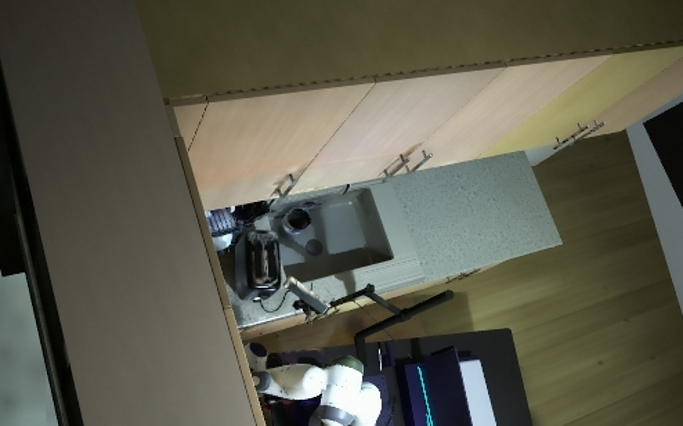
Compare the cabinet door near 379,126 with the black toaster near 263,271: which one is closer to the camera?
The cabinet door
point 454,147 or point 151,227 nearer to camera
Point 151,227
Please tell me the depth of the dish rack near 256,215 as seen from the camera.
2.45 metres
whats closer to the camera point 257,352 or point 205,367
Point 205,367
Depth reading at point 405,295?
4.02 metres
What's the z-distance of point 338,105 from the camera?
1.69 metres
